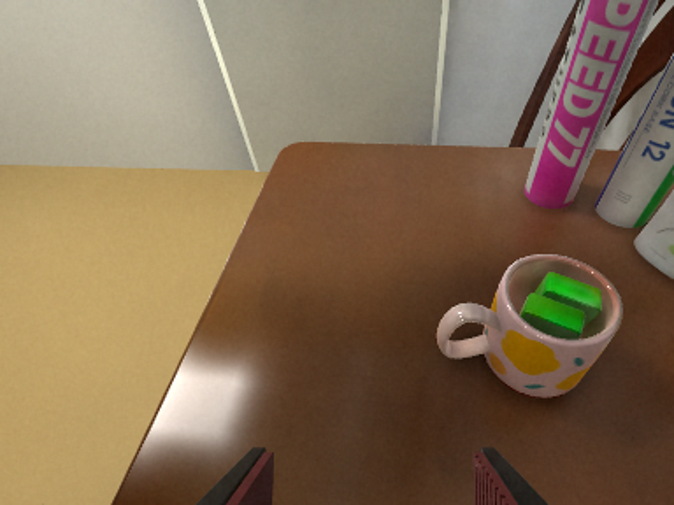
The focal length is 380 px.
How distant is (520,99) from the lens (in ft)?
4.799

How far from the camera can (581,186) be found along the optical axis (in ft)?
1.752

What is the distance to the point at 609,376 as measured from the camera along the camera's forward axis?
349 mm

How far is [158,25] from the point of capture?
5.007 ft

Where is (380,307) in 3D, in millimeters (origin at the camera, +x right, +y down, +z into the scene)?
(51, 63, 437)

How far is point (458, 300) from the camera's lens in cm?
42.9

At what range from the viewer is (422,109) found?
156.0 centimetres

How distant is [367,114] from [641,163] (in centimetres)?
132.0

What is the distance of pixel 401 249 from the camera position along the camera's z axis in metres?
0.492

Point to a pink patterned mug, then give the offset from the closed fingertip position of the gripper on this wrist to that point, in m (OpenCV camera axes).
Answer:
[543,376], offset (0.163, 0.030, 0.183)

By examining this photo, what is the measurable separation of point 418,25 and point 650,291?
4.136ft

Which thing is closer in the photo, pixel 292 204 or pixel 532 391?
pixel 532 391

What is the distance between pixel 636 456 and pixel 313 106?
62.69 inches

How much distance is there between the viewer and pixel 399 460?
12.95 inches

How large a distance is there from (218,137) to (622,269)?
1778 millimetres

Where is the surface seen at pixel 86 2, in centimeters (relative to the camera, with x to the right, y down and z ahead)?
(-90.3, -91.4, 151.5)

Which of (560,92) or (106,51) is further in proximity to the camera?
(106,51)

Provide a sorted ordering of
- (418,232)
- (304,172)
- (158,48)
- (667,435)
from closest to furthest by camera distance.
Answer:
(667,435), (418,232), (304,172), (158,48)
